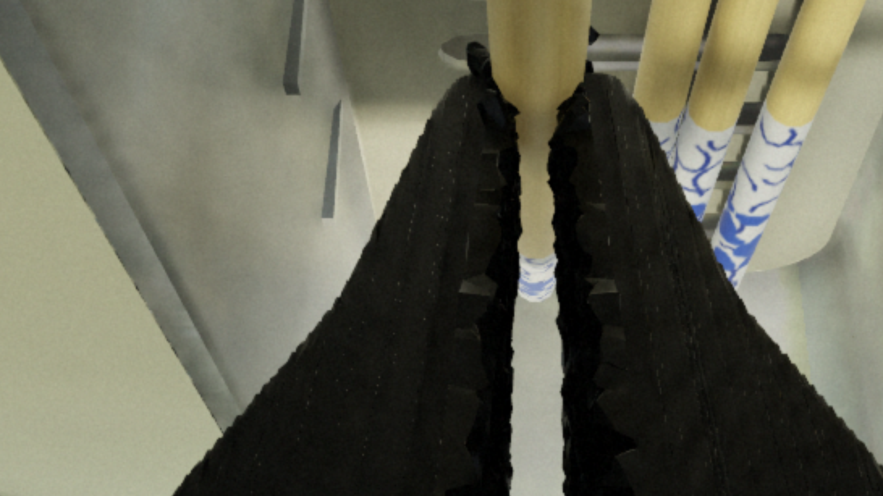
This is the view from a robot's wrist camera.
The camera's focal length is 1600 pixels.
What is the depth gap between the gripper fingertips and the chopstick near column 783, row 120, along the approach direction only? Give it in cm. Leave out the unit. 6.3
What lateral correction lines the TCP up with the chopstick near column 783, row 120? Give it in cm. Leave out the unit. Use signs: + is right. 3.4
